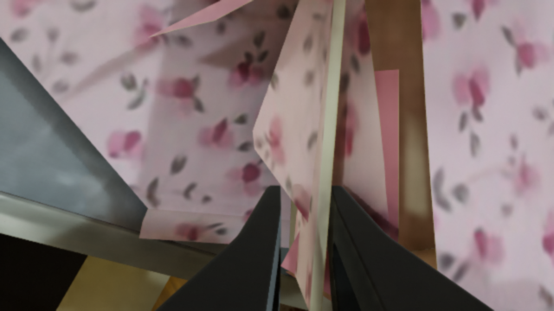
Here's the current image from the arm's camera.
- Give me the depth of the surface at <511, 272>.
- 147 mm
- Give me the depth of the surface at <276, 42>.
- 211 mm
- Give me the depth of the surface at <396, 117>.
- 130 mm
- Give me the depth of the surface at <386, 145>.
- 135 mm
